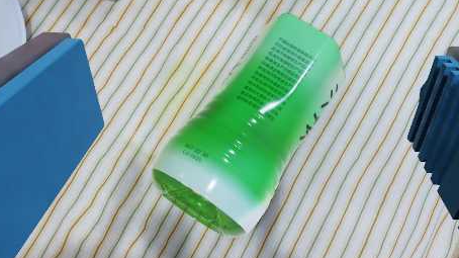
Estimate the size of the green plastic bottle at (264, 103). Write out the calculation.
Actual size: about 12.5 cm
Endpoints: (190, 215), (315, 27)
Size in pixels = sqrt((315 - 190)^2 + (215 - 27)^2) = 226 px
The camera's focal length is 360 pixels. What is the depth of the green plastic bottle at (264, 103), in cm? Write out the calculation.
Distance from the camera = focal length * actual size / size in pixels = 360 * 12.5 / 226 = 19.9 cm
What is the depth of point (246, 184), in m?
0.181
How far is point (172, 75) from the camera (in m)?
0.259
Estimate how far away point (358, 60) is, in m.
0.255
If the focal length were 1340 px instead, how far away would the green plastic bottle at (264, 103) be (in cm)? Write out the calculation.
Distance from the camera = focal length * actual size / size in pixels = 1340 * 12.5 / 226 = 74.1 cm
